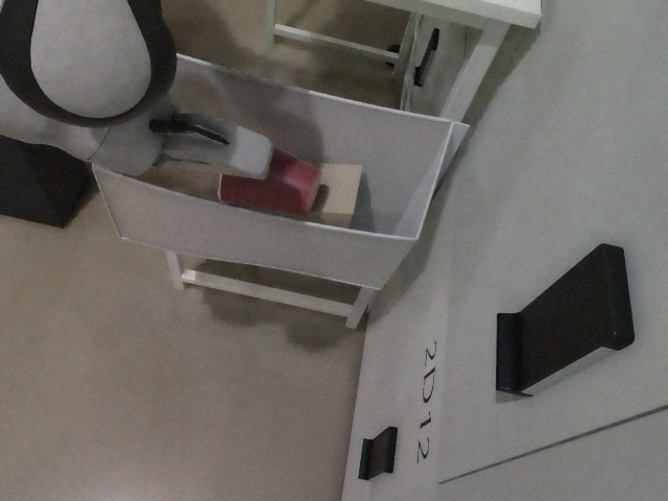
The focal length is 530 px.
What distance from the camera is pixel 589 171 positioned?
318mm

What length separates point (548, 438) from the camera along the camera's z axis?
294 mm

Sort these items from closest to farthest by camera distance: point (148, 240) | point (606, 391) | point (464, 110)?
point (606, 391)
point (464, 110)
point (148, 240)

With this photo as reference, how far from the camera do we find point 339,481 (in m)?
0.949

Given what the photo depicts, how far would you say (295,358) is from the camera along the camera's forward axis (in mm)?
1048

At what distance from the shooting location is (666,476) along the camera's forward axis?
0.669 ft

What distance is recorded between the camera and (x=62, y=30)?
0.287 m

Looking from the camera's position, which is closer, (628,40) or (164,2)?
(628,40)

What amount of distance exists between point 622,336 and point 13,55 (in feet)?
1.132

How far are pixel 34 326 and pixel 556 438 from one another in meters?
0.992

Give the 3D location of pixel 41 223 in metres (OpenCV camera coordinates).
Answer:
(-0.610, -0.055, 1.108)

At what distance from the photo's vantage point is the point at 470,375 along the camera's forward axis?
0.436 m

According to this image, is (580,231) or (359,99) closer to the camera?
(580,231)

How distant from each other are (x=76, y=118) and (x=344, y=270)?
440mm

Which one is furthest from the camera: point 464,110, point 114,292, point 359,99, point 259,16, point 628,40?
point 259,16

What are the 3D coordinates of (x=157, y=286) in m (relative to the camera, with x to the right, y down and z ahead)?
(-0.359, 0.073, 1.078)

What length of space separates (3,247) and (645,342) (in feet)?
3.802

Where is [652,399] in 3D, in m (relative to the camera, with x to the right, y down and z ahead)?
(0.132, 0.062, 0.221)

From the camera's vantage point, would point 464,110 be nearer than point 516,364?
No

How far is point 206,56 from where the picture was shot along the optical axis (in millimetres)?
1417

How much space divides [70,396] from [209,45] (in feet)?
3.148

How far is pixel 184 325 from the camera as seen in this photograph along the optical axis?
1047mm

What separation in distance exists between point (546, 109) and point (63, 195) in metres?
0.975
